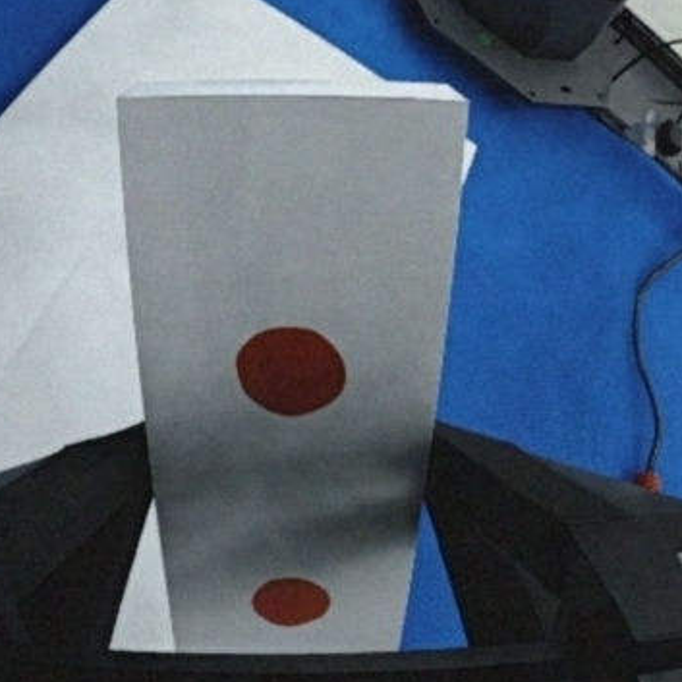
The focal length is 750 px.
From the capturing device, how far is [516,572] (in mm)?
131

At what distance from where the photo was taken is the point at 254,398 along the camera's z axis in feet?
0.441

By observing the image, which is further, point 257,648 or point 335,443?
point 257,648

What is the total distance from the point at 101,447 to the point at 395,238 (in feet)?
0.212

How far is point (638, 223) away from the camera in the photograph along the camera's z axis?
525 mm

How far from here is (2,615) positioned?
83 millimetres

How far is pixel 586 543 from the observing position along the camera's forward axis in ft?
0.288

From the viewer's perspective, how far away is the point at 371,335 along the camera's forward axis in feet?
0.427

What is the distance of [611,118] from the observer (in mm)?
529

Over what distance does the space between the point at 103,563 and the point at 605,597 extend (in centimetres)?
8.8

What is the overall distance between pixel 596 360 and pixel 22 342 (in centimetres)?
33.7

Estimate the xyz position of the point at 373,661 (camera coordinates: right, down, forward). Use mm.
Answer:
(4, 38, 83)

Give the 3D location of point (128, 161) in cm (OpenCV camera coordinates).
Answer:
(-3.3, -2.9, 11.3)

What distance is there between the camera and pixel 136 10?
363 millimetres

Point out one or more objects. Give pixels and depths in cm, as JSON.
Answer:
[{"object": "white block", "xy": [312, 520], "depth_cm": 14.9}]

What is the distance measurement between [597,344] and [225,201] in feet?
1.281
